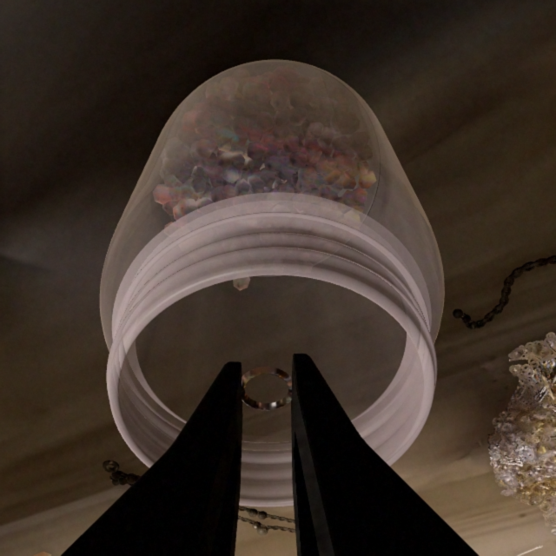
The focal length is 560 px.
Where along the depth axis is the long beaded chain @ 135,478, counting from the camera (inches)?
12 in
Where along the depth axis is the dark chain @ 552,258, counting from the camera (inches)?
9 in
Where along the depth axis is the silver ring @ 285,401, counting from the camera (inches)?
5 in
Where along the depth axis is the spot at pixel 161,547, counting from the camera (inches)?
2 in
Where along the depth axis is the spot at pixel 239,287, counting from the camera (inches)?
8 in
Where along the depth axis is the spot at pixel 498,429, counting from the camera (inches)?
11 in
